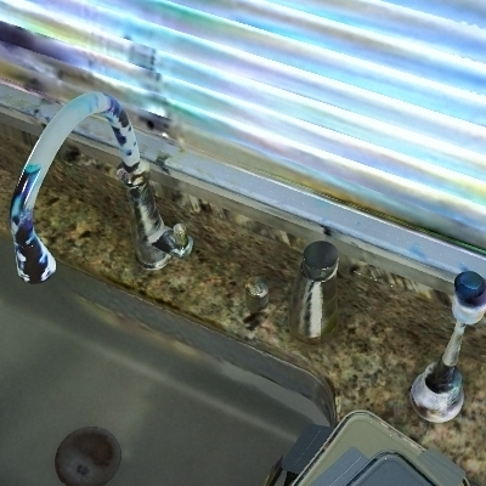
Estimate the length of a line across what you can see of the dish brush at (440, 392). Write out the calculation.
Actual span ≈ 7.0 cm
Opposite edges: (412, 385), (463, 399)
Span in the image = √((463 - 412)² + (399 - 385)²) = 53 px
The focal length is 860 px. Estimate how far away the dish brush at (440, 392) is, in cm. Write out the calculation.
Distance = focal length · actual span / span in the image = 860 · 7.0 / 53 = 113.6 cm
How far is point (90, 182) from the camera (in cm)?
136.0
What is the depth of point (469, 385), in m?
1.20
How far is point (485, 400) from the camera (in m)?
1.19
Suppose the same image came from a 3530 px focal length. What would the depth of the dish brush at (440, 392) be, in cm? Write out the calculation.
Distance = focal length · actual span / span in the image = 3530 · 7.0 / 53 = 466.2 cm
